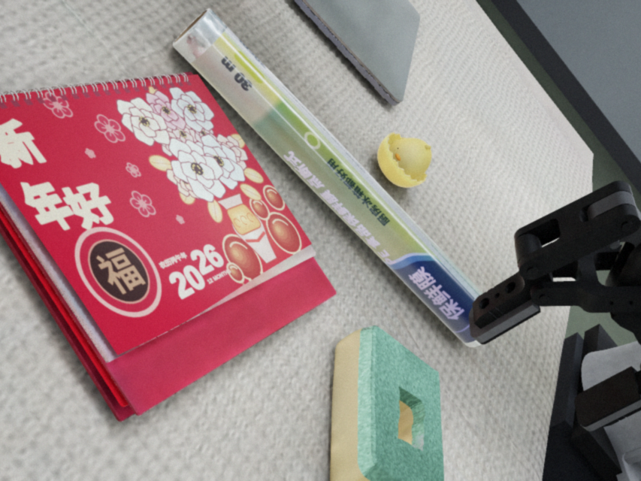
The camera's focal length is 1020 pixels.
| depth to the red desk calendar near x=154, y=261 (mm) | 507 |
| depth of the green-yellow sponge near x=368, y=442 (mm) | 549 |
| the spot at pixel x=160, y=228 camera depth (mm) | 526 |
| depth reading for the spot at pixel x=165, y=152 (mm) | 570 |
